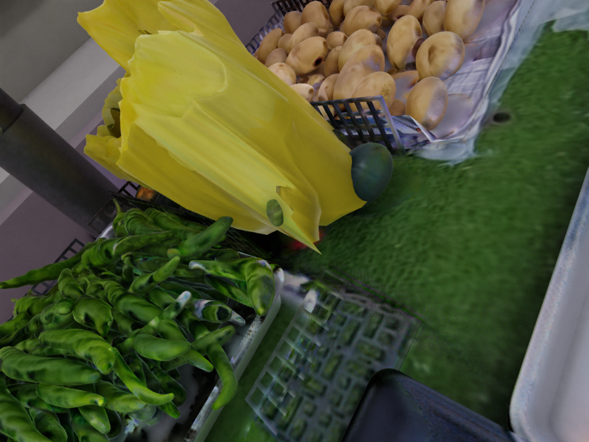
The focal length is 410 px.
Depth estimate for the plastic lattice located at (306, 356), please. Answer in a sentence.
That's 50.0 cm.
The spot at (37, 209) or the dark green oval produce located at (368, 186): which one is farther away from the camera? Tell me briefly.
Probably the spot at (37, 209).
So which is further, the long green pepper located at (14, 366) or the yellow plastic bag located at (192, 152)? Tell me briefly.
Looks like the long green pepper.
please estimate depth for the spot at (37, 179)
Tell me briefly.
Approximately 105.6 cm.
